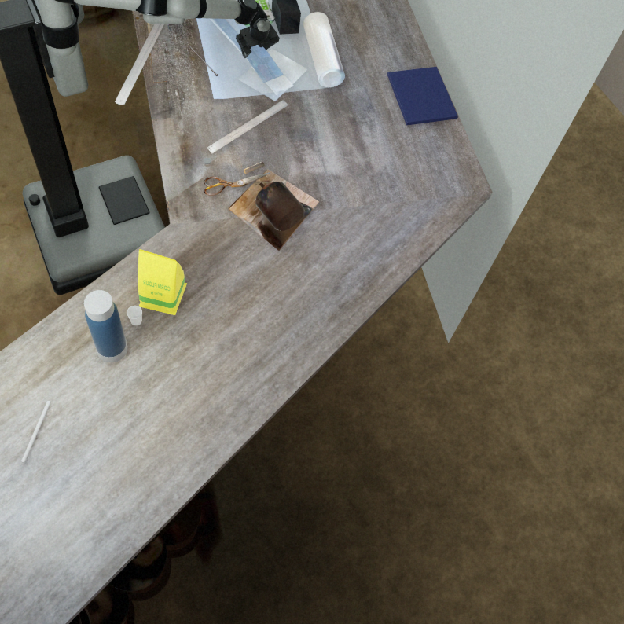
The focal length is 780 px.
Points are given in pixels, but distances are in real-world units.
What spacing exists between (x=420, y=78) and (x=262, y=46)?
20.80 inches

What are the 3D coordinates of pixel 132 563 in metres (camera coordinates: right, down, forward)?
(-0.551, 0.770, 2.457)

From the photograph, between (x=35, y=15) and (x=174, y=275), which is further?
(x=35, y=15)

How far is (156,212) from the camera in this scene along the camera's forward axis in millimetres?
3112

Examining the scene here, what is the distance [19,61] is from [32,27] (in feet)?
0.41

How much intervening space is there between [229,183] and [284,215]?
0.791 ft

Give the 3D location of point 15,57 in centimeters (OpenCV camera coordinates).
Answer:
(-86.9, -74.2, 221.9)

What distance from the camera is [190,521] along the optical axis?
2.54 meters

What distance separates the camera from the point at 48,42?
2067 millimetres

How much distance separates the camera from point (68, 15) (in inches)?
79.81

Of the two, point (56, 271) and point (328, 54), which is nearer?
point (328, 54)

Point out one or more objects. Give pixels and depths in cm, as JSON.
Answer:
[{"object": "yellow bag", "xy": [163, 280], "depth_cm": 191.6}, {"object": "dark blue notebook", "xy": [424, 93], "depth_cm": 244.4}, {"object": "blue thermos", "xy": [108, 338], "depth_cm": 183.2}, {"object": "white roll", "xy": [335, 74], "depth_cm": 244.0}]

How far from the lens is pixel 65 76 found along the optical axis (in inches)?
91.26

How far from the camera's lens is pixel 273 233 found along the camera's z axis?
2.16 meters

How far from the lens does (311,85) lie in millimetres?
2435

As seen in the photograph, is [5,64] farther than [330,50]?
No

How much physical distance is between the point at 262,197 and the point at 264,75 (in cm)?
50.3

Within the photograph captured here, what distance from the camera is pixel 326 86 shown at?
242.9cm
